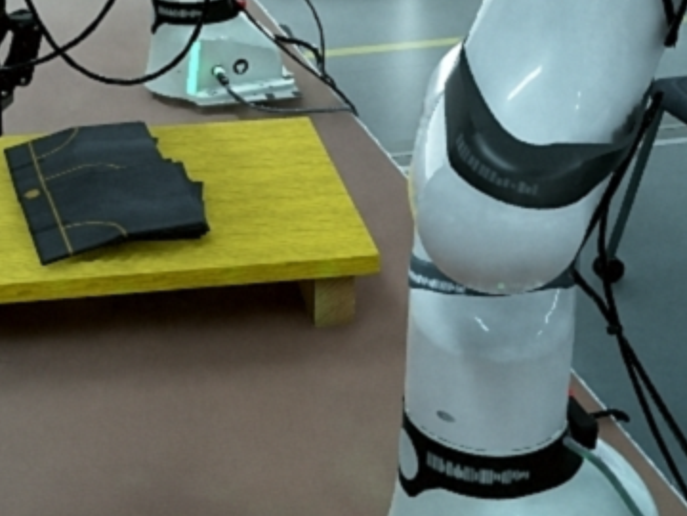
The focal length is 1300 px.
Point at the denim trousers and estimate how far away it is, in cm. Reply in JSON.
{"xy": [67, 197], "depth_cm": 134.7}
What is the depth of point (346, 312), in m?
1.292
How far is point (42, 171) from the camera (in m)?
1.416
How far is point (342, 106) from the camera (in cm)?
185.3
